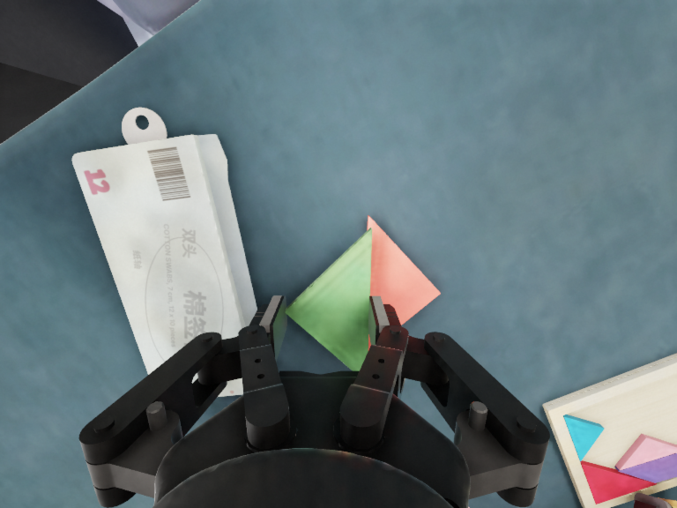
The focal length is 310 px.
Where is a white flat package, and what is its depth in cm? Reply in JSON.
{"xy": [163, 203], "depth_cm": 18.6}
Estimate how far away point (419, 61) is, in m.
0.173
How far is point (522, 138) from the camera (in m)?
0.184
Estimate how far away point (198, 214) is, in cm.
18.7
